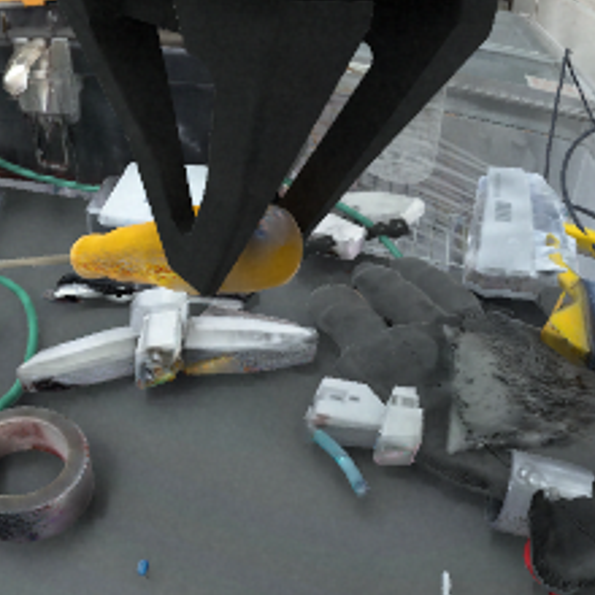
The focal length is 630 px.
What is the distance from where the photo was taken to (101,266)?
0.180 metres

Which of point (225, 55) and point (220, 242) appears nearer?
point (225, 55)

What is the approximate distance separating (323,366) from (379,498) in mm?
84

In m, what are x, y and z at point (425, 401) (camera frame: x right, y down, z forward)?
(0.058, 0.045, 0.273)

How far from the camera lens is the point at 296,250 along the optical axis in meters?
0.138

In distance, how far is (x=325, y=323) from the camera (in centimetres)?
31.9

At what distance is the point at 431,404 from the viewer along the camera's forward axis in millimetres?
272

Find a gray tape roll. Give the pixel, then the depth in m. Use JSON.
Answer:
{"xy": [22, 523], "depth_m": 0.203}

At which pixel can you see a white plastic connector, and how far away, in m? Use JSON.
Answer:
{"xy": [347, 415], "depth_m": 0.267}

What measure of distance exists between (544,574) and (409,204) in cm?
27.9

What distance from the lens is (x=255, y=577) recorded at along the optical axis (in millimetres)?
214

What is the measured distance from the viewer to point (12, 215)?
1.379ft

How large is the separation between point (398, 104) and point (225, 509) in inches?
7.00

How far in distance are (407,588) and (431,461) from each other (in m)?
0.057

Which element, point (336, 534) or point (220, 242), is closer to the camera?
point (220, 242)

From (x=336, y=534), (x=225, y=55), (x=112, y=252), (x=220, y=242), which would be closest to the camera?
(x=225, y=55)

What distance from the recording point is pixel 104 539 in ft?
0.716

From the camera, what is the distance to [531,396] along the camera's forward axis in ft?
0.934

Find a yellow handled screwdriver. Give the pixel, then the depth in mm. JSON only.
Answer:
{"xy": [123, 255], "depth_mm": 167}

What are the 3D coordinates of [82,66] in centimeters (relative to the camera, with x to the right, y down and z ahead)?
(-13.4, -15.1, 36.8)

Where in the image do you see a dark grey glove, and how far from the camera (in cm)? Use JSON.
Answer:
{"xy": [507, 377], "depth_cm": 29.1}
